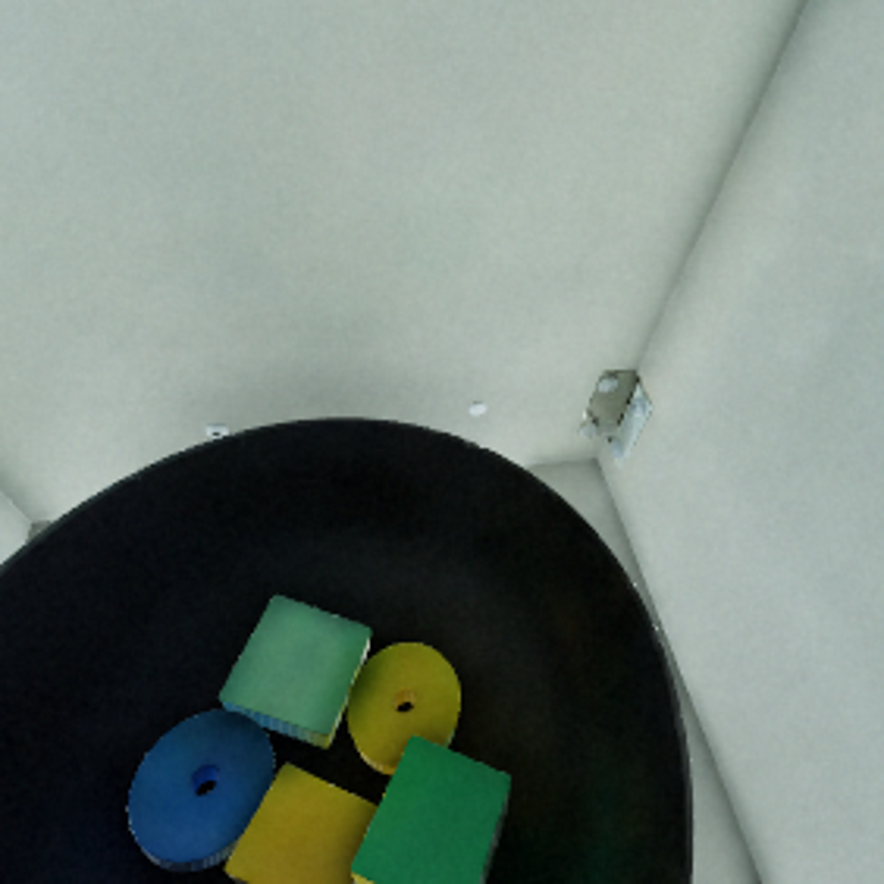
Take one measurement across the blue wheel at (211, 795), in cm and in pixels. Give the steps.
Real span ~ 3.4 cm
Edges: (144, 757), (250, 818)
Span in the image = sqrt((250 - 144)**2 + (818 - 757)**2) = 122 px
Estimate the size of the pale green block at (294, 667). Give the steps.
Real span ~ 3.4 cm
Edges: (245, 648), (350, 690)
Span in the image = sqrt((350 - 245)**2 + (690 - 648)**2) = 113 px
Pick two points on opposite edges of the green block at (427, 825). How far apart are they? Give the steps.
Real span ~ 3.3 cm
Edges: (379, 805), (495, 855)
Span in the image = sqrt((495 - 379)**2 + (855 - 805)**2) = 126 px
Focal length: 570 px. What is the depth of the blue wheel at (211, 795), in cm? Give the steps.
Distance from the camera = focal length * real span / span in the image = 570 * 3.4 / 122 = 15.9 cm
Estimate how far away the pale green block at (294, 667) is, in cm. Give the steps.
Distance from the camera = focal length * real span / span in the image = 570 * 3.4 / 113 = 17.2 cm
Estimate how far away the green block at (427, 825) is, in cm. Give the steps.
Distance from the camera = focal length * real span / span in the image = 570 * 3.3 / 126 = 14.9 cm
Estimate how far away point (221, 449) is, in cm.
17.2
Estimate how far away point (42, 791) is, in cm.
14.7
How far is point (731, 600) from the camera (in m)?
0.189
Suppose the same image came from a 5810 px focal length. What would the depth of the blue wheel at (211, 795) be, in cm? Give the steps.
Distance from the camera = focal length * real span / span in the image = 5810 * 3.4 / 122 = 161.9 cm
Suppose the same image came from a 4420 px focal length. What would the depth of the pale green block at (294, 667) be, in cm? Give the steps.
Distance from the camera = focal length * real span / span in the image = 4420 * 3.4 / 113 = 133.0 cm
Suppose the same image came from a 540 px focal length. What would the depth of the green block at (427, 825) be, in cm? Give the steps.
Distance from the camera = focal length * real span / span in the image = 540 * 3.3 / 126 = 14.1 cm
